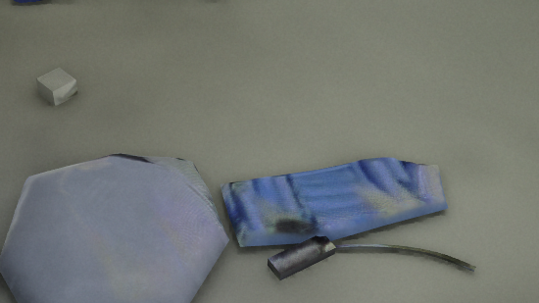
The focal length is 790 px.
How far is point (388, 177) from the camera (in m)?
0.794
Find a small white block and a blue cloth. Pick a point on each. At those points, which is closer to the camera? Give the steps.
Small white block: pixel (54, 86), depth ≈ 82.5 cm
Blue cloth: pixel (276, 215), depth ≈ 74.5 cm
Depths: 74.5 < 82.5
Closer to the camera: blue cloth
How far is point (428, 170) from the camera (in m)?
0.810
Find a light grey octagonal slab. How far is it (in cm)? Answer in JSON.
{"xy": [95, 277], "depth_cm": 64.6}
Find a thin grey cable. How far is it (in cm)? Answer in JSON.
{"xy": [395, 247], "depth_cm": 75.0}
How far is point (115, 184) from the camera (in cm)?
71.1
